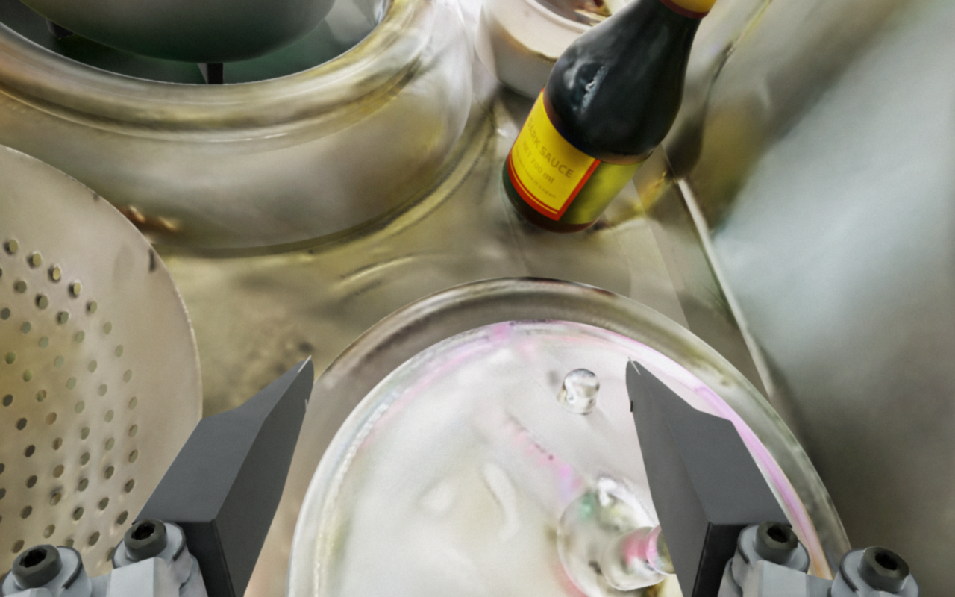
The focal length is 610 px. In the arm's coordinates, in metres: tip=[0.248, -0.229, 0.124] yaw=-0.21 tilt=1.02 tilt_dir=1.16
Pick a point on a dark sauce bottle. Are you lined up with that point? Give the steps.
Dark sauce bottle: pixel (593, 128)
Going straight down, the gripper lands at: (370, 481)
Offset right in the image ≈ 0.117 m
Offset up in the image ≈ 0.223 m
Image right, in the arm's axes = (cos(yaw), sin(yaw)) = (cos(-0.21), sin(-0.21)) = (0.978, -0.208)
Image up, in the arm's axes = (-sin(yaw), cos(yaw)) = (0.208, 0.978)
Move = offset right × image right + offset up × image up = 0.117 × (0.978, -0.208) + 0.223 × (0.208, 0.978) = (0.161, 0.194) m
Target = tip + move = (0.248, -0.229) + (0.161, 0.194) = (0.409, -0.035) m
Length of the move = √(0.161² + 0.194²) = 0.252 m
Lined up (within 0.02 m)? 0.252 ≥ 0.02, so no
